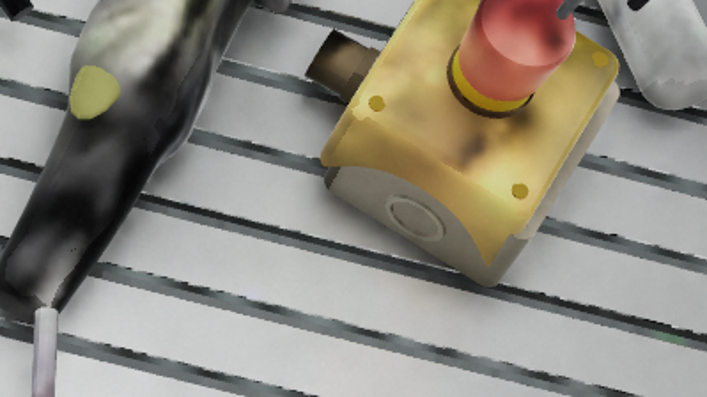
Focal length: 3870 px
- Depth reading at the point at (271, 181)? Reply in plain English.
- 1.4 metres.
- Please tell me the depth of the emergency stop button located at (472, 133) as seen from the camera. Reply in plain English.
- 1.3 metres or so.
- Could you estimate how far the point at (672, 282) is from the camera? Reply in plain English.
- It's roughly 1.4 metres from the lens.
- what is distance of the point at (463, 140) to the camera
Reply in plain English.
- Depth: 1.3 metres.
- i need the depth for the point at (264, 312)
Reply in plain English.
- The camera is 1.3 metres from the point at (264, 312).
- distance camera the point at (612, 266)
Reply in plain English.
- It's 1.4 metres away.
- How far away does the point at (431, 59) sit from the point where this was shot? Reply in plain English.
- Close to 1.3 metres.
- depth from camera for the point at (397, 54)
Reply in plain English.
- I'd say 1.3 metres.
